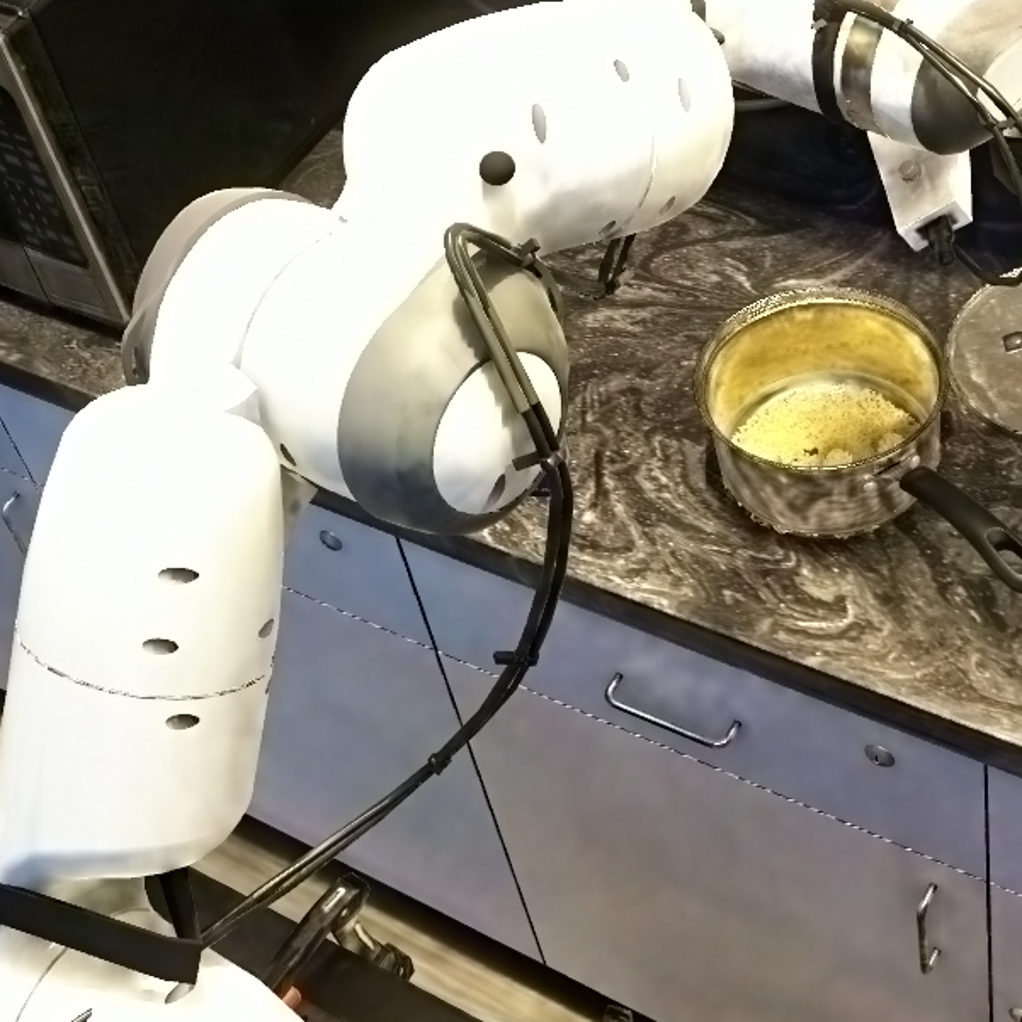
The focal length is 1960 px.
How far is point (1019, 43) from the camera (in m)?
0.987
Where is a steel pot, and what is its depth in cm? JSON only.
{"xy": [845, 337], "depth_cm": 146.2}
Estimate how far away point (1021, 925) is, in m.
1.438
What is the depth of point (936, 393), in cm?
139.8
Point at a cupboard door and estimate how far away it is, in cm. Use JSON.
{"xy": [650, 837], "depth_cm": 169.9}
